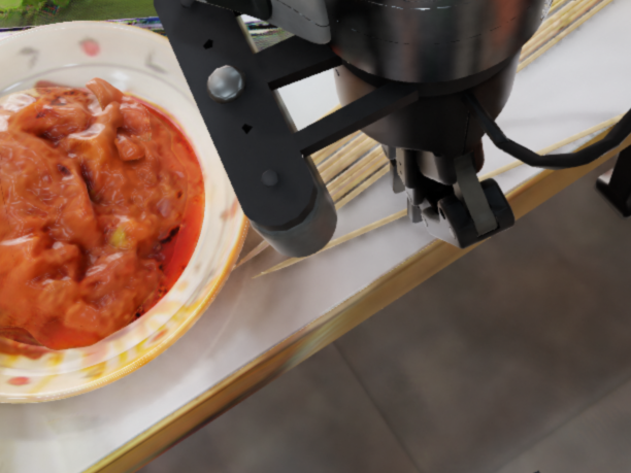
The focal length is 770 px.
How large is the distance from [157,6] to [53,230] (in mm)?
180

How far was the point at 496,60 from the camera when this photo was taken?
250 millimetres

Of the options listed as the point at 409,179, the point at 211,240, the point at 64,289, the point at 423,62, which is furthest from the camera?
the point at 211,240

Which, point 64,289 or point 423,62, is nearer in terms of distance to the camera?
point 423,62

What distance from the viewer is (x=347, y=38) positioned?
24.5cm

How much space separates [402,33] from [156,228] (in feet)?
0.835

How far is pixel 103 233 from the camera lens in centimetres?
43.6

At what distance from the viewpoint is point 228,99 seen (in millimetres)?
273

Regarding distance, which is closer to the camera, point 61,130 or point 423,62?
point 423,62

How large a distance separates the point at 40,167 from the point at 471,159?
0.809ft

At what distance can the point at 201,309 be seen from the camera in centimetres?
40.1

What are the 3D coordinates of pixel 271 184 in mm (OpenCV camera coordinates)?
(-15, -17, 259)

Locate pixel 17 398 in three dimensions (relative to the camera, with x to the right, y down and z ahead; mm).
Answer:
(-154, 84, 394)

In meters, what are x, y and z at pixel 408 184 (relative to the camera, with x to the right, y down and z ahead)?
(0.045, -0.025, 0.373)

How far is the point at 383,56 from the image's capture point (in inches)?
9.60

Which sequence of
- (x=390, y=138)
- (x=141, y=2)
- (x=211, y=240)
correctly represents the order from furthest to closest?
(x=141, y=2)
(x=211, y=240)
(x=390, y=138)

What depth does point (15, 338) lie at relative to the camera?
1.439 ft

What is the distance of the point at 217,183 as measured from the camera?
45.5cm

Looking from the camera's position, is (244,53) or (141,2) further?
(141,2)

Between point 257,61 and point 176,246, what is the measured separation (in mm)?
194

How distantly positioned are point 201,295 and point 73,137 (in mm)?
131

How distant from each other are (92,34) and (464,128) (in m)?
0.282

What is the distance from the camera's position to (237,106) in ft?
0.896
